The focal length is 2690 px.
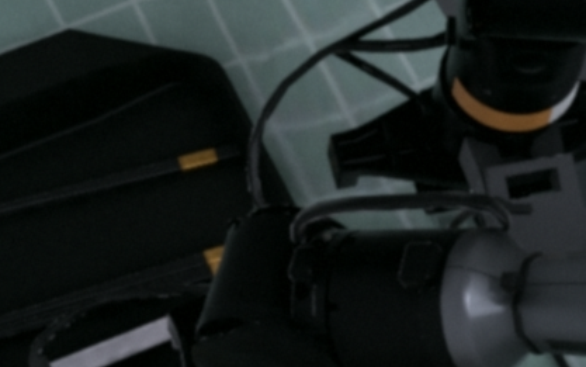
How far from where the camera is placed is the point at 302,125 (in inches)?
53.06

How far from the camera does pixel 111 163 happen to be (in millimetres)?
1328

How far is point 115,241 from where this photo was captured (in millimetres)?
1310

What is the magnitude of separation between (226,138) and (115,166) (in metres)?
0.057

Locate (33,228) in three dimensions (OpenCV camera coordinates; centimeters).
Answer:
(-12.7, 2.2, 131.0)

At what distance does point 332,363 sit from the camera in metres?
1.003

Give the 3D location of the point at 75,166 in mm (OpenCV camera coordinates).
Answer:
(-107, -8, 1326)

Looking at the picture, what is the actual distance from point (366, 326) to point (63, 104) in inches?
14.79

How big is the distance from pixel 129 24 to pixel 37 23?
0.047 metres

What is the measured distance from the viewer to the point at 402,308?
0.979 meters

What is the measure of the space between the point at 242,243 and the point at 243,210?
294mm

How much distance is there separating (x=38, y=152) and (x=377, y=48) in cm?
24.5

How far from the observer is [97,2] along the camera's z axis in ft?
4.498

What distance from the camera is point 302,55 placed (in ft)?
4.481

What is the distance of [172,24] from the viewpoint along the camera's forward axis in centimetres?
136.8

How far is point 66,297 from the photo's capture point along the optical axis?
128.9 centimetres

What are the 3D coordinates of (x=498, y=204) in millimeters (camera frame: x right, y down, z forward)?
(75, 8, 983)
